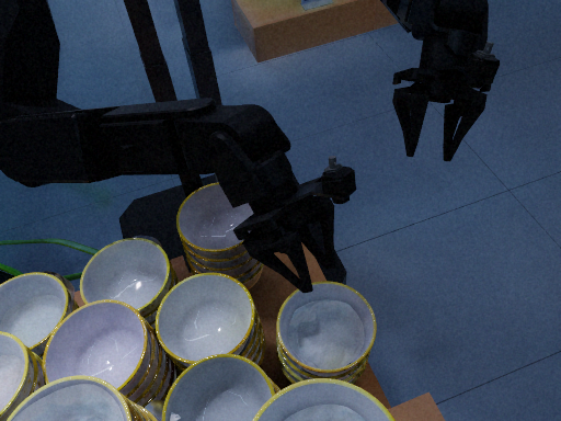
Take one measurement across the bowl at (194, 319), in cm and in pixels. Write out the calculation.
True size ≈ 11.9 cm
Edges: (155, 327), (254, 307)
Apparent size = √((254 - 155)² + (327 - 307)²) = 101 px
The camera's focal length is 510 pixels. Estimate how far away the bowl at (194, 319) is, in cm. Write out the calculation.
Distance from the camera = focal length × true size / apparent size = 510 × 11.9 / 101 = 60.1 cm
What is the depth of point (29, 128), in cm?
62.3
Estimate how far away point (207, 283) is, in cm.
65.4
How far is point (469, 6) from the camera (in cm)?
58.9
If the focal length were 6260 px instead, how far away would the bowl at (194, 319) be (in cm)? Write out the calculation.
Distance from the camera = focal length × true size / apparent size = 6260 × 11.9 / 101 = 737.6 cm
